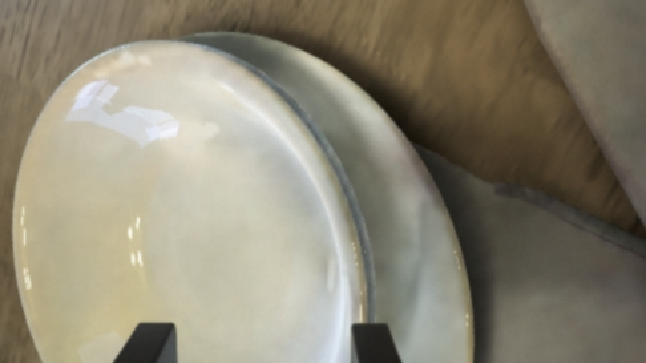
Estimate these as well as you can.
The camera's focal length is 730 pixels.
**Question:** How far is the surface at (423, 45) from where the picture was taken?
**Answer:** About 0.211 metres from the camera.

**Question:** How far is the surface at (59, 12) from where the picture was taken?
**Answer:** About 0.287 metres from the camera.

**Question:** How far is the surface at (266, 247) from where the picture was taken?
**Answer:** About 0.233 metres from the camera.

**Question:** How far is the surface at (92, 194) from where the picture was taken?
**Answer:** About 0.254 metres from the camera.

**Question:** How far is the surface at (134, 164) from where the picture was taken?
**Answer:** About 0.252 metres from the camera.

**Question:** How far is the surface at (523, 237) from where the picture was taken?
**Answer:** About 0.202 metres from the camera.

